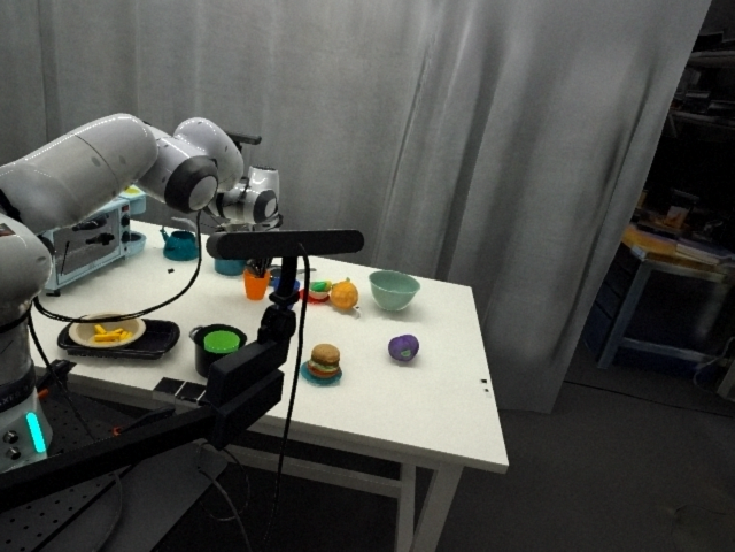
- The orange cup seen at <252, 284> or the green cup seen at <211, 339>: which one is farther away from the camera?
- The orange cup
- Work out how far the large pale green bowl seen at <396, 284> is from the camera's viewpoint. Measure in metres.
- 1.65 meters
- depth of the point at <552, 359>
Measure in metres.
- 2.42 meters
- Camera distance of the black baking tray seen at <160, 334>, in metres?
- 1.25 meters
- Does the purple toy vegetable seen at <401, 346> lie farther from the camera than the teal kettle seen at <183, 244>? Answer yes or no.
- No
- Are the camera and the point at <436, 267> separated by more than 4 meters? Answer yes or no.
- No
